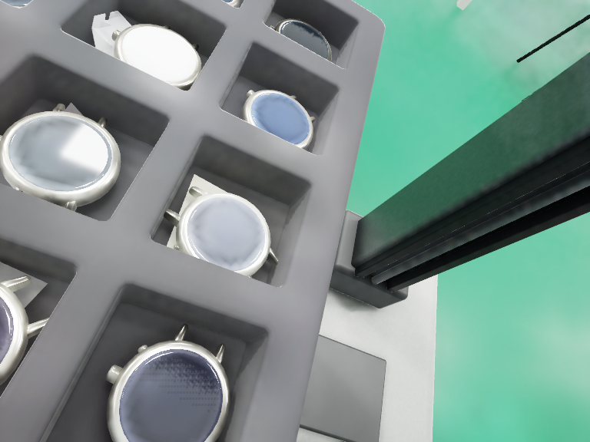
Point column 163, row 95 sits 0.16 m from the camera.
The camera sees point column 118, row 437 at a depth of 0.12 m.
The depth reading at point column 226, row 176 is 0.19 m.
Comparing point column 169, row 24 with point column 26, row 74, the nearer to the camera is point column 26, row 74.
